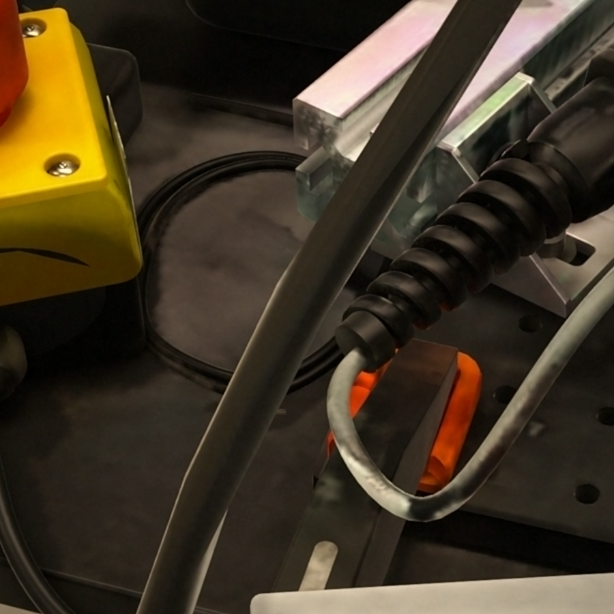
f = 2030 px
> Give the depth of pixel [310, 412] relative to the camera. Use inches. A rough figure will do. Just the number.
20
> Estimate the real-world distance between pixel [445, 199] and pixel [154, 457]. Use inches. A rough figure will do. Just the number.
4
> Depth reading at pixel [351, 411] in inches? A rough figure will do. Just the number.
19
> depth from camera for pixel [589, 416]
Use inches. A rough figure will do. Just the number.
19
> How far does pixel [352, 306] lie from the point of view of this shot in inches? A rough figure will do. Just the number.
17
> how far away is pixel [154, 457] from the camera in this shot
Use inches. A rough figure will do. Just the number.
20
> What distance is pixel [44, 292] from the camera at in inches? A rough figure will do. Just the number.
20
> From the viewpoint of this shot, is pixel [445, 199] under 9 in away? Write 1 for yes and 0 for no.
0
